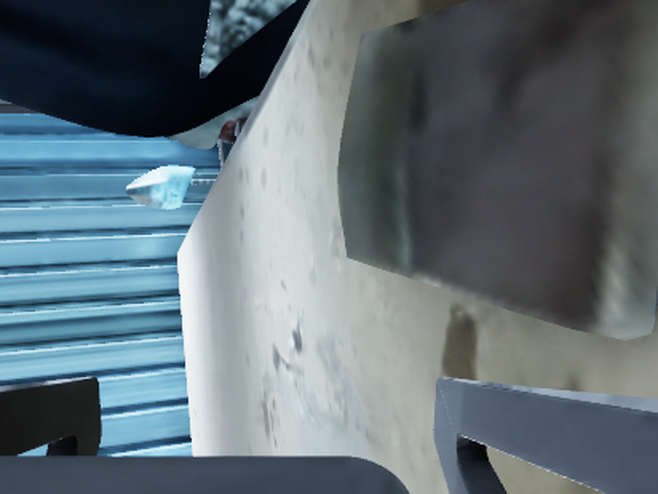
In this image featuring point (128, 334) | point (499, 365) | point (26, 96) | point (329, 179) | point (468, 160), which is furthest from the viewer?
point (128, 334)

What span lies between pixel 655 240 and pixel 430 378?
13.4 centimetres

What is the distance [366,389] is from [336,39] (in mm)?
205

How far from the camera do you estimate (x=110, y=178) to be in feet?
4.370

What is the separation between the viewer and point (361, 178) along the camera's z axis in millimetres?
240

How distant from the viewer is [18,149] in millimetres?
1266

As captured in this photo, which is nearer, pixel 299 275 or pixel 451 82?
pixel 451 82

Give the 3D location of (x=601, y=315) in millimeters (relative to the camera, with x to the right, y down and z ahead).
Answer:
(73, 18, 160)

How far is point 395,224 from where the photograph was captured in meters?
0.223

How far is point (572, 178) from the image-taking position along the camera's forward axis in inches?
6.31

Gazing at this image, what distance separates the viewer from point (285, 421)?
47.4 centimetres

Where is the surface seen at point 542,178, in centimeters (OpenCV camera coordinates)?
(6.0, -2.0, 16.7)

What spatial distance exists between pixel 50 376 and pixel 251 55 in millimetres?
860

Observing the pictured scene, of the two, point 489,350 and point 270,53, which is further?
point 270,53

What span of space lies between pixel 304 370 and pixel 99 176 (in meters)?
1.082

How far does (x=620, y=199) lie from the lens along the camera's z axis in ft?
0.498

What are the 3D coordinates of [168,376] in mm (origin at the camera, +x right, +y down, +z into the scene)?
(-371, 299, 1276)

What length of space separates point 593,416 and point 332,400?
31.5 cm

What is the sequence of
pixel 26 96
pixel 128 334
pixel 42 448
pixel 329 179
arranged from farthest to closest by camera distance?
pixel 128 334, pixel 42 448, pixel 26 96, pixel 329 179

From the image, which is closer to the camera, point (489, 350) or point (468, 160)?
point (468, 160)

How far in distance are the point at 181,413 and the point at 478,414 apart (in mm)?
1274

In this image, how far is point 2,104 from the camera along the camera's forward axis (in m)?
1.219

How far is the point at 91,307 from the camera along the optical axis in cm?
125.3
